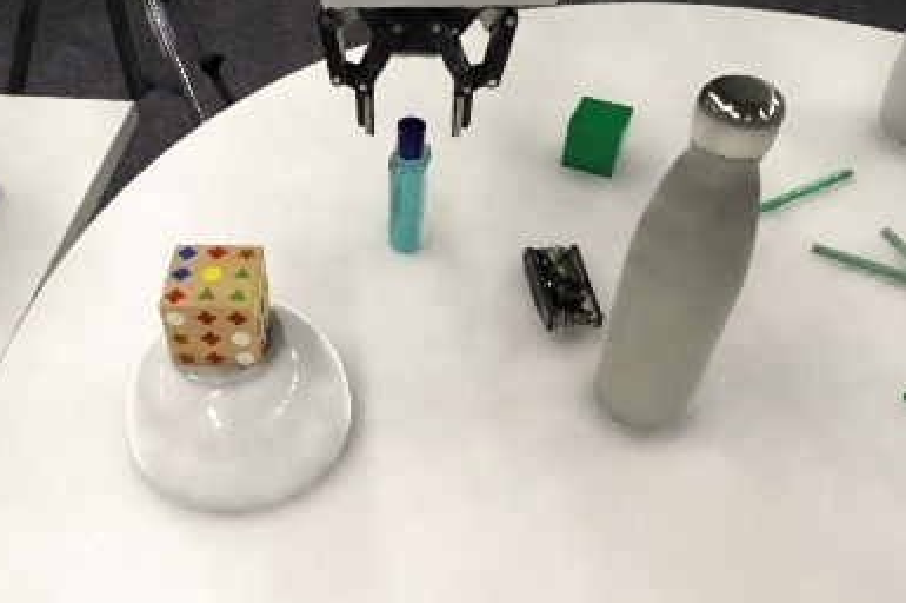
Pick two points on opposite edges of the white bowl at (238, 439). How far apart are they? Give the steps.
Actual size ≈ 14.4 cm
Edges: (129, 437), (345, 382)
Apparent size = √((345 − 129)² + (437 − 382)²) = 223 px
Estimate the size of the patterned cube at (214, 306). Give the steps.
Actual size ≈ 7.4 cm
Edges: (214, 244), (214, 366)
Apparent size = 366 − 244 = 122 px
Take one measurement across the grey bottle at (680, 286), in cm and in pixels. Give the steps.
Actual size ≈ 6.9 cm
Edges: (621, 267), (736, 305)
Apparent size = √((736 − 621)² + (305 − 267)²) = 121 px
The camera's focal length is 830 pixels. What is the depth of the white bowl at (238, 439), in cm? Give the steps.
Depth = focal length × actual size / apparent size = 830 × 14.4 / 223 = 53.6 cm
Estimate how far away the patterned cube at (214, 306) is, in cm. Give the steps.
Depth = focal length × actual size / apparent size = 830 × 7.4 / 122 = 50.3 cm
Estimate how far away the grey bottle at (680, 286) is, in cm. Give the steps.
Depth = focal length × actual size / apparent size = 830 × 6.9 / 121 = 47.3 cm
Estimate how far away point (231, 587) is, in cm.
49.7
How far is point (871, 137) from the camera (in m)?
0.82
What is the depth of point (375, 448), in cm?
56.6
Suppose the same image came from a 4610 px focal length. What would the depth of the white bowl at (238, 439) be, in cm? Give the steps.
Depth = focal length × actual size / apparent size = 4610 × 14.4 / 223 = 297.7 cm
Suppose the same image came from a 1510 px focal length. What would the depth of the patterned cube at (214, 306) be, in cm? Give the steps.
Depth = focal length × actual size / apparent size = 1510 × 7.4 / 122 = 91.6 cm
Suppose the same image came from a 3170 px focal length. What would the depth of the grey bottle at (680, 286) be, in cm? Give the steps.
Depth = focal length × actual size / apparent size = 3170 × 6.9 / 121 = 180.8 cm
